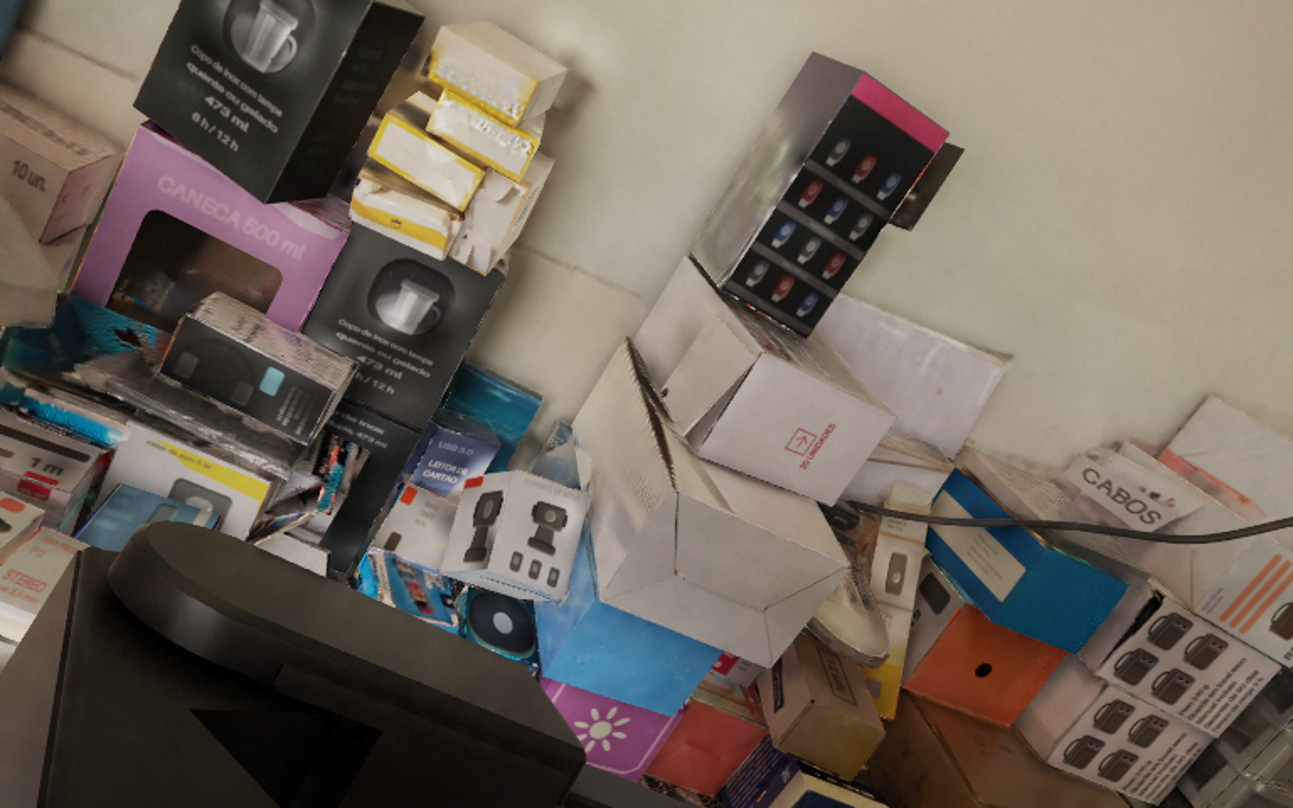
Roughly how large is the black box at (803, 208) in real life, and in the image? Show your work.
Real size ≈ 20.3 cm
Opposite edges: (741, 302), (885, 86)
Apparent size = √((885 − 741)² + (302 − 86)²) = 260 px
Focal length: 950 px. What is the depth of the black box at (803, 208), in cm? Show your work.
Distance from the camera = focal length × real size ÷ apparent size = 950 × 20.3 ÷ 260 = 74.2 cm
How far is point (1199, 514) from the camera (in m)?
0.94
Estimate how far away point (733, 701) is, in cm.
86.8
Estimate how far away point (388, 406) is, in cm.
81.3
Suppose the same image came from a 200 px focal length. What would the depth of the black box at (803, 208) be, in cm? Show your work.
Distance from the camera = focal length × real size ÷ apparent size = 200 × 20.3 ÷ 260 = 15.6 cm
